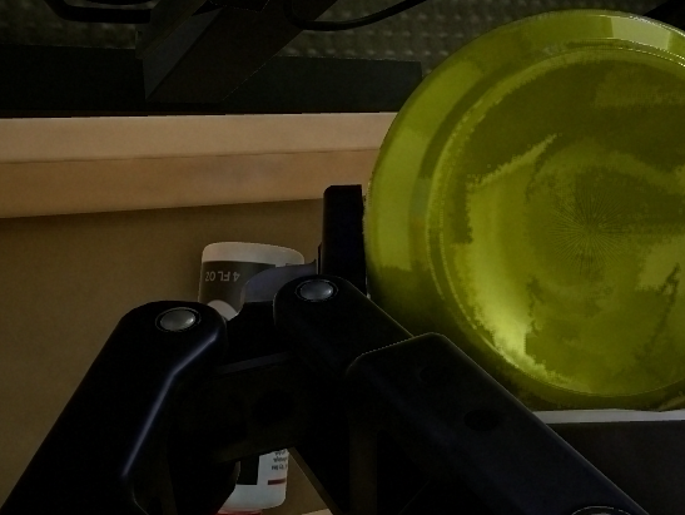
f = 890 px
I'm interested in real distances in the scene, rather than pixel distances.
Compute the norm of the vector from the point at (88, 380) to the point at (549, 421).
About 5.3 centimeters.
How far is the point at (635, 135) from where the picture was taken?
About 12.9 centimeters.
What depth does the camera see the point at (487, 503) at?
About 8.0 centimeters.
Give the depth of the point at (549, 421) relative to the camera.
About 10.0 centimeters.
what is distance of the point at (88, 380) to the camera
About 10.5 centimeters.
